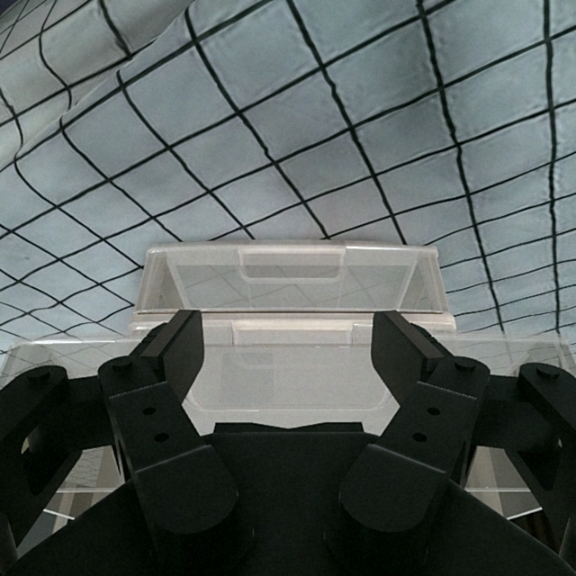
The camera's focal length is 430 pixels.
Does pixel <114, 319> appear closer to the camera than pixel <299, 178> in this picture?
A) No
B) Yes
A
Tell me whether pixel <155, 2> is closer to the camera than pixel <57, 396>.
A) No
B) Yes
A
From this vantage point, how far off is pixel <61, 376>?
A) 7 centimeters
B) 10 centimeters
B
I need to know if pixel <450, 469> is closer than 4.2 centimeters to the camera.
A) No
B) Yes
A
